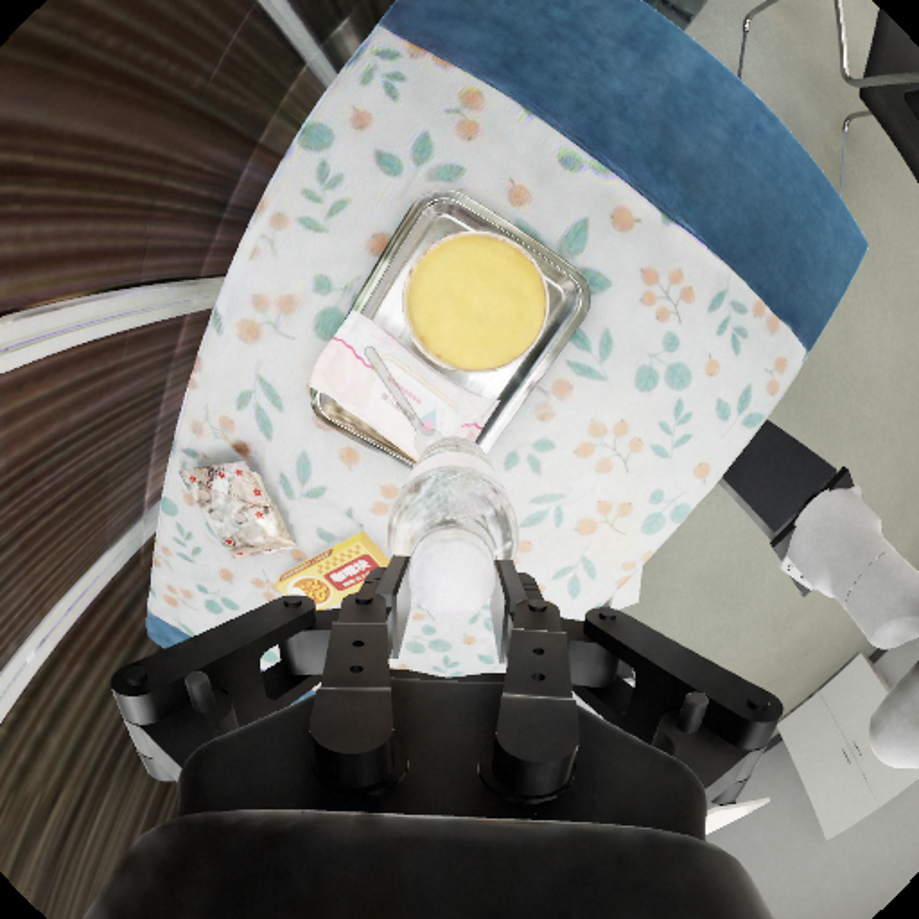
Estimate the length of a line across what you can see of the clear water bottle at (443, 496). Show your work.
Real size: about 4.8 cm
Edge pixels: (398, 495), (511, 499)
Size in pixels = sqrt((511 - 398)^2 + (499 - 495)^2) = 113 px
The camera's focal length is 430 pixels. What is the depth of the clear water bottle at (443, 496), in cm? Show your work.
Distance from the camera = focal length * real size / size in pixels = 430 * 4.8 / 113 = 18.3 cm
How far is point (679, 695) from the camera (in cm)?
7.1
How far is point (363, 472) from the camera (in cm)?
45.2
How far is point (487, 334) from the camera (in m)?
0.34
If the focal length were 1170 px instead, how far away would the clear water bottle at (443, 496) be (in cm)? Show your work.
Distance from the camera = focal length * real size / size in pixels = 1170 * 4.8 / 113 = 49.7 cm
